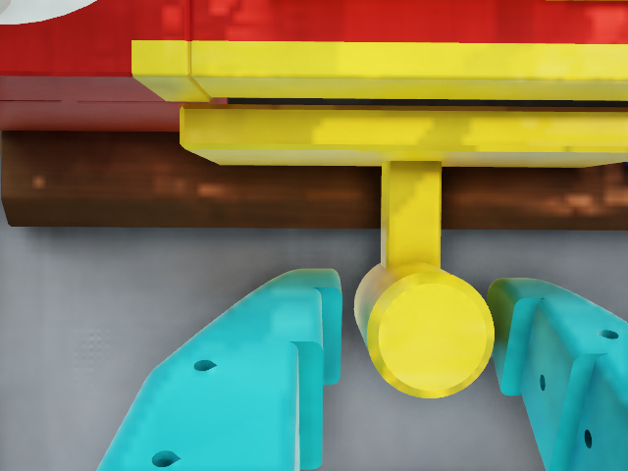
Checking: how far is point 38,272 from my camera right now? Approx. 91 millimeters.
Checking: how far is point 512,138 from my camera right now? Approx. 60 millimeters.
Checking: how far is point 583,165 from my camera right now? Approx. 80 millimeters.
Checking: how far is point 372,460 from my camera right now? Approx. 93 millimeters.
